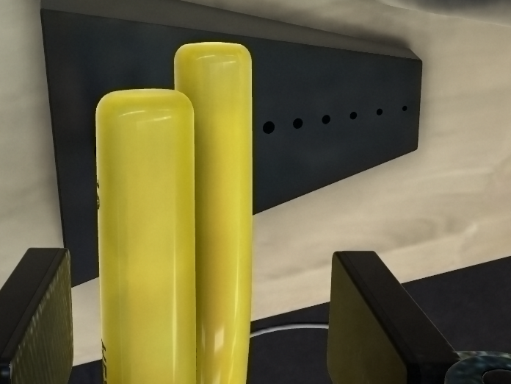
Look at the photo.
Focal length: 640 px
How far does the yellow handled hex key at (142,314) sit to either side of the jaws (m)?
left by 0.011 metres

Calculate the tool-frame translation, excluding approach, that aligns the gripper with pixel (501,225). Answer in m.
right by 0.186 metres, down by 0.075 metres

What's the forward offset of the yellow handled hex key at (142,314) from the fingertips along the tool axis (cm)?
0.9 centimetres

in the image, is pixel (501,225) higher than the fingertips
yes

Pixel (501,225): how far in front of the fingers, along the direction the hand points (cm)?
26.2 centimetres

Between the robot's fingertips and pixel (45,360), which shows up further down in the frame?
pixel (45,360)

